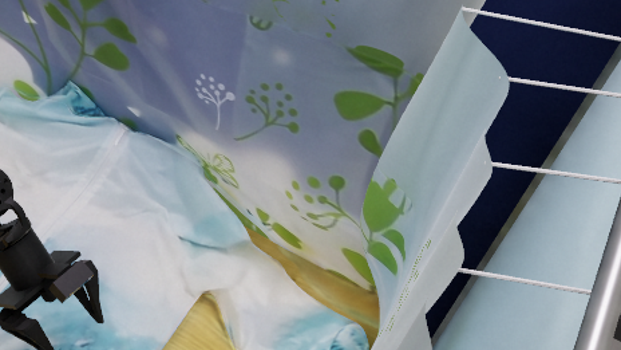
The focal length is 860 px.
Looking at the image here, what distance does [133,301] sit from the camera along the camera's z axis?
1.205 m

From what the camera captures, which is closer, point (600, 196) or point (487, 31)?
point (600, 196)

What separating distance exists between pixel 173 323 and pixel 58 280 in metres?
0.314

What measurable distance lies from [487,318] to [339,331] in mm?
292

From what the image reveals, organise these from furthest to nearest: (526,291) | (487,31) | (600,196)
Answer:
(487,31) > (526,291) > (600,196)

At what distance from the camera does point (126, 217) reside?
4.221 ft

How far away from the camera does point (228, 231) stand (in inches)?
49.79

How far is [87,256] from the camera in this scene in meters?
1.234

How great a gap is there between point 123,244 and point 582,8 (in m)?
0.701

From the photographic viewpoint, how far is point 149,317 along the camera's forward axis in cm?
119.5

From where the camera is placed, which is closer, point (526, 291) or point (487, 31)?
point (526, 291)

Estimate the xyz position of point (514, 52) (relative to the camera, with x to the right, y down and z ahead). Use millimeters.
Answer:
(235, -140, 1030)

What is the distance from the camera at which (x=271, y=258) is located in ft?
4.171

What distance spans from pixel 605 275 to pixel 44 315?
84.9 centimetres

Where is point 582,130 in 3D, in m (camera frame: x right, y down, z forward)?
(0.298, -0.048, 0.982)

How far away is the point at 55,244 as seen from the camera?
123.8cm

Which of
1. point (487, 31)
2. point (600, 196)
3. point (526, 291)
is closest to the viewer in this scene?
point (600, 196)

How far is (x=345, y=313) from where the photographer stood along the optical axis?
1.272 m

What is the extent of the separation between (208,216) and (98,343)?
0.249m

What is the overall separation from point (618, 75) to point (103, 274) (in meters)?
0.724

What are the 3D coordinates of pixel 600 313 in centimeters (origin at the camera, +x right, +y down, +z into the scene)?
(16.4, 7.9, 50.4)

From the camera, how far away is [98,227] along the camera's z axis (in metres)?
1.275
